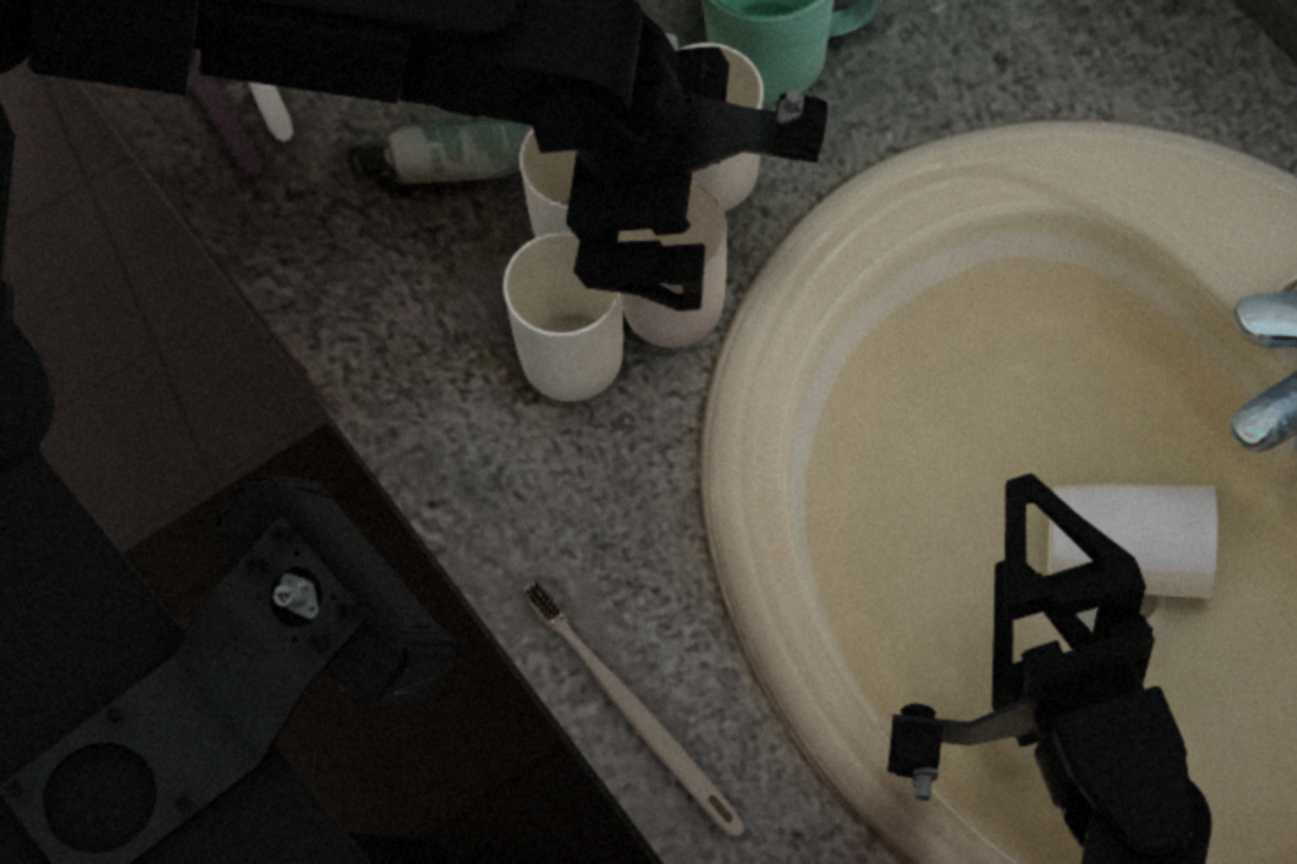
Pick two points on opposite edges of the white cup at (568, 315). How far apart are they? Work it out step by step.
Physical size ≈ 6.5 cm
Edge pixels: (512, 329), (622, 302)
Size in the image = sqrt((622 - 512)^2 + (329 - 302)^2) = 113 px
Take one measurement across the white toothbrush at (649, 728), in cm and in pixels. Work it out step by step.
Physical size ≈ 18.0 cm
Edge pixels: (526, 586), (740, 833)
Size in the image = sqrt((740 - 526)^2 + (833 - 586)^2) = 327 px
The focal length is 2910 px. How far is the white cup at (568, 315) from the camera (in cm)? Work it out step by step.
Depth = focal length * physical size / size in the image = 2910 * 6.5 / 113 = 167.4 cm
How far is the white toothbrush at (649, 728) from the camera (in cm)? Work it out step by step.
Depth = focal length * physical size / size in the image = 2910 * 18.0 / 327 = 160.2 cm
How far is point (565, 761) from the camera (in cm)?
240.2
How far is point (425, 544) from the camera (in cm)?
162.7
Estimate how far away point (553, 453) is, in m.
1.646
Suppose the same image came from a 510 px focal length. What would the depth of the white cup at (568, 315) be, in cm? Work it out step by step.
Depth = focal length * physical size / size in the image = 510 * 6.5 / 113 = 29.3 cm
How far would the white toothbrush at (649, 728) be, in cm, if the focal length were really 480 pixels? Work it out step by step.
Depth = focal length * physical size / size in the image = 480 * 18.0 / 327 = 26.4 cm
